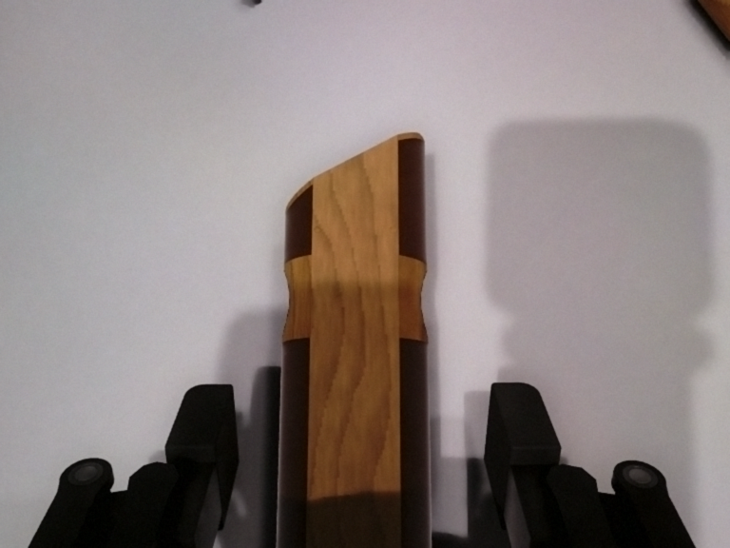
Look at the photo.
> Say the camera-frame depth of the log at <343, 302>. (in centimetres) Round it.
roughly 13cm
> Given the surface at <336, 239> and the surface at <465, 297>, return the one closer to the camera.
the surface at <336, 239>
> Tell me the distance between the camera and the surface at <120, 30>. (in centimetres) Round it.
roughly 18cm
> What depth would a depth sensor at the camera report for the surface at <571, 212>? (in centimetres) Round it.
roughly 16cm
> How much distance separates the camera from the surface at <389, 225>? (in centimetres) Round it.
roughly 13cm
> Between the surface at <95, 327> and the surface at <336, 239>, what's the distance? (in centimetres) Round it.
roughly 7cm
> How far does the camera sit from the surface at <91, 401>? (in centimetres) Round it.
roughly 16cm
